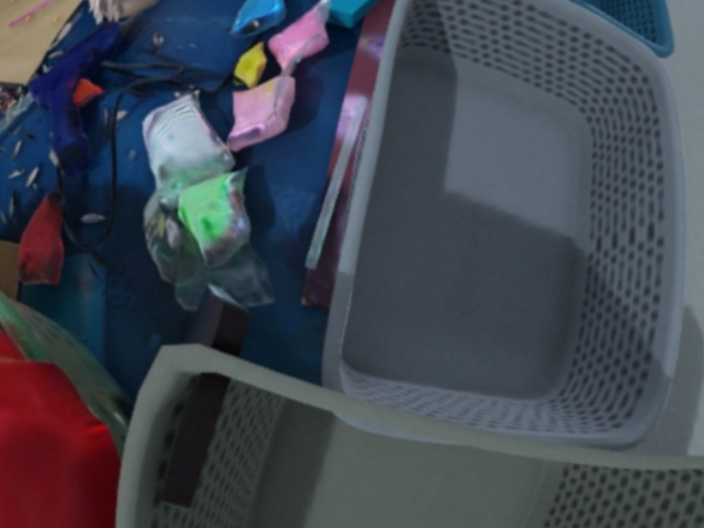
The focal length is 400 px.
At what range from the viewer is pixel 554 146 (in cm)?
28.8

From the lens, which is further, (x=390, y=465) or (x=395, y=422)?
(x=390, y=465)

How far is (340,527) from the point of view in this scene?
23.7 cm

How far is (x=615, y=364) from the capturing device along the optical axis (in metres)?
0.200

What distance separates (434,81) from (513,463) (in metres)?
0.298

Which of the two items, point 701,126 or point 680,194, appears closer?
point 680,194

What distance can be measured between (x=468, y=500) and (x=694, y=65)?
472mm

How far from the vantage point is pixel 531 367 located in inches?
10.30

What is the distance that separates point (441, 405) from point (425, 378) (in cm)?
5.9

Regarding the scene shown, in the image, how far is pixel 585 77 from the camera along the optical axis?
238mm

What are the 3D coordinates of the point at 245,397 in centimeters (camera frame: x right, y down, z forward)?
(-4.9, 6.1, 17.1)

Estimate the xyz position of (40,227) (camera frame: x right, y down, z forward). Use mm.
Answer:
(-227, -25, 227)

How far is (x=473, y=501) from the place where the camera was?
245 mm

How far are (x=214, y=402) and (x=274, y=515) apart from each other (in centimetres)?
18.2

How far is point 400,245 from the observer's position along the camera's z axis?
26.6 cm

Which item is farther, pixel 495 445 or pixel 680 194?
pixel 680 194

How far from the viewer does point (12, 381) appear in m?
0.116
